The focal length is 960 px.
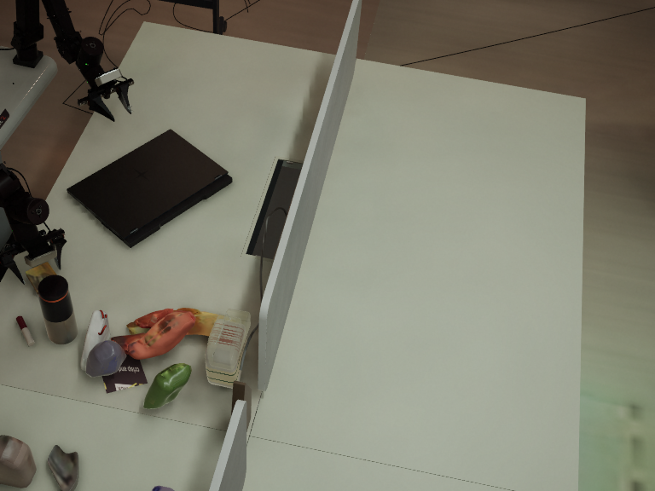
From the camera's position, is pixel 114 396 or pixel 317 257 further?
pixel 317 257

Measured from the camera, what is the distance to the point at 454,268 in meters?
2.465

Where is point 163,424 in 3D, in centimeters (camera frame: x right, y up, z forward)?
(-36.3, -39.5, 211.0)

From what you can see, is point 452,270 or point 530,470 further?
point 452,270

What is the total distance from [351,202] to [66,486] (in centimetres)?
106.4

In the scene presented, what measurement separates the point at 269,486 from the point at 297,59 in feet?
4.790

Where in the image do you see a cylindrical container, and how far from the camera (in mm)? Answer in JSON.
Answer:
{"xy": [52, 285], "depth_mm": 2119}

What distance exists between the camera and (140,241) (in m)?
2.446

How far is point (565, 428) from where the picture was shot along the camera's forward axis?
2172 mm

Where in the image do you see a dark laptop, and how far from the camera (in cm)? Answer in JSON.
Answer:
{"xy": [177, 176], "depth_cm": 257.8}

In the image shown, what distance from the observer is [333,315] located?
2.339 metres

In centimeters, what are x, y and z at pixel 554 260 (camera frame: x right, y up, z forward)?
(59.7, -3.9, 250.7)

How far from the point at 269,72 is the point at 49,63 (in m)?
0.666

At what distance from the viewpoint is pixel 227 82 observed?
2.897 meters

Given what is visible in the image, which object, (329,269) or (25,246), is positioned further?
(329,269)

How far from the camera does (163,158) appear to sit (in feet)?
8.601

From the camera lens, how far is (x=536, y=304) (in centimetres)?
240.5

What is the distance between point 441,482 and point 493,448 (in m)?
0.151

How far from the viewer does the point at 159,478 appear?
2.023 m
